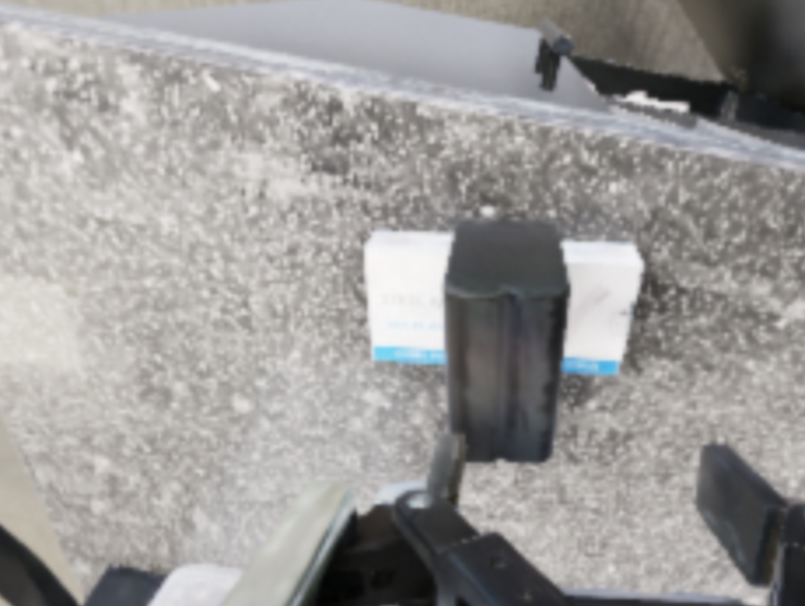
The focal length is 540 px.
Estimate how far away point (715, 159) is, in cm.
20.9
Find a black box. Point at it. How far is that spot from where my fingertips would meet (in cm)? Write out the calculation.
Where the fingertips would meet: pixel (578, 457), depth ≈ 16.9 cm
Black box: pixel (502, 324), depth ≈ 16.3 cm
Forward = object depth - fingertip depth = 16.3 - 16.9 = -0.6 cm
Right of the fingertips ≈ -2.4 cm
Down from the fingertips ≈ -4.1 cm
Total distance = sqrt(forward^2 + right^2 + down^2) = sqrt((-0.6)^2 + (-2.4)^2 + (-4.1)^2) = 4.8 cm
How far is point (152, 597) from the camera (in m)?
0.372
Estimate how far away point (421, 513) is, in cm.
11.1
